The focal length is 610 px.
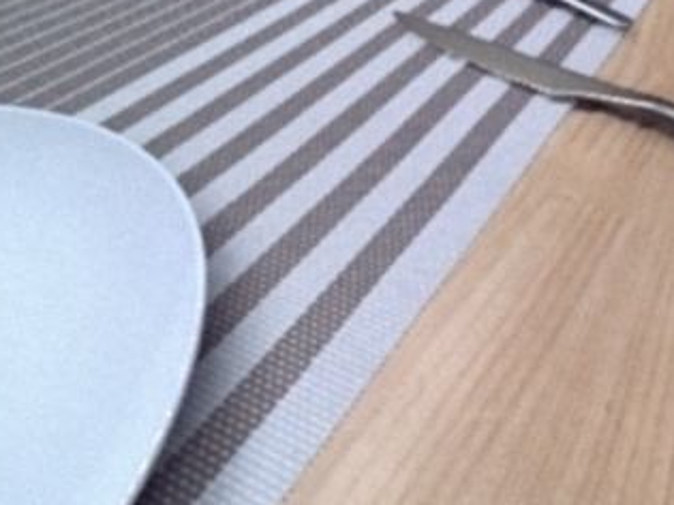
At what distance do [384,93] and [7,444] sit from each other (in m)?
0.146

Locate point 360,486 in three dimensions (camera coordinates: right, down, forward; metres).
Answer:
(0.007, 0.047, 0.133)

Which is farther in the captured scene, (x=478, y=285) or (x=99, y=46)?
(x=99, y=46)

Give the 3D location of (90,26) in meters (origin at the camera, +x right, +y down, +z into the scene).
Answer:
(-0.097, -0.097, 0.295)

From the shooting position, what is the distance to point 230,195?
20.1 centimetres

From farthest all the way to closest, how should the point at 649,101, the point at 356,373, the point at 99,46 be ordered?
the point at 99,46 > the point at 649,101 > the point at 356,373

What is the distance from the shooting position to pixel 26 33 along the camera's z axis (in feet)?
0.973

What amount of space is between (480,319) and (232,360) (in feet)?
0.192

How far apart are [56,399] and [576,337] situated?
114 mm

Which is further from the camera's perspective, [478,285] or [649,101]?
[649,101]

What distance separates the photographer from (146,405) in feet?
0.452

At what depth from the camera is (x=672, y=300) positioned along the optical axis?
0.144m

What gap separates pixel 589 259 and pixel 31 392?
0.434 feet

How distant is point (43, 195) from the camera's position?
20.2 cm

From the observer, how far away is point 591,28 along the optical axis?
0.792 ft

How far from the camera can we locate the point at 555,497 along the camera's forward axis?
0.395 feet

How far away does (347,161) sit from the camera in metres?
0.203

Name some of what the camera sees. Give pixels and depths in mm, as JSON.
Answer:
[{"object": "table knife", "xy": [662, 112], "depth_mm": 185}]
